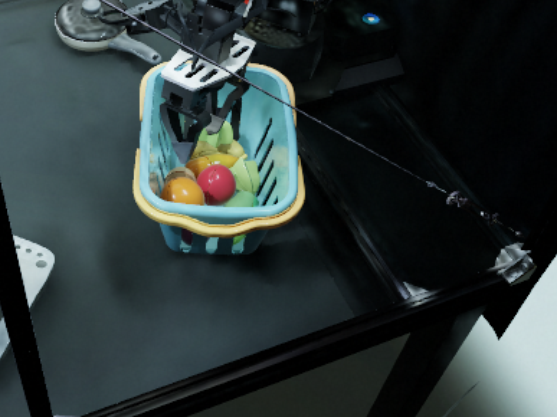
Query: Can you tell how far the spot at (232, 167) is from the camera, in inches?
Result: ~40 inches
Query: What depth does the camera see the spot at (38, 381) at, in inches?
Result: ~26 inches
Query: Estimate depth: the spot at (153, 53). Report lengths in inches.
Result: ~44 inches
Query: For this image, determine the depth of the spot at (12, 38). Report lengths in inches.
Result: ~45 inches
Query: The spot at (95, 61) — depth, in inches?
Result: ~45 inches
